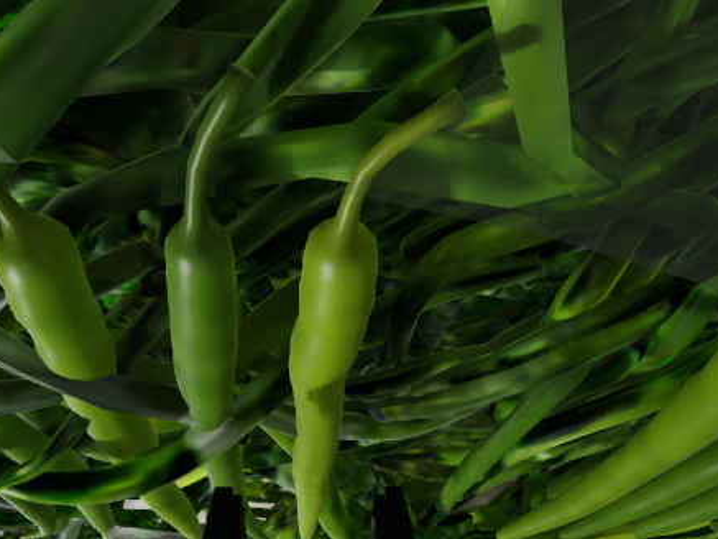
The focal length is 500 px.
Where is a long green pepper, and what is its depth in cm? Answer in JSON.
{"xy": [68, 339], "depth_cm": 9.3}
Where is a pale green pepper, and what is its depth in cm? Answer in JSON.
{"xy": [327, 308], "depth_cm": 8.5}
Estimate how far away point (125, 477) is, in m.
0.126
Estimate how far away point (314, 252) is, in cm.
8.0
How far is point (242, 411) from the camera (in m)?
0.126
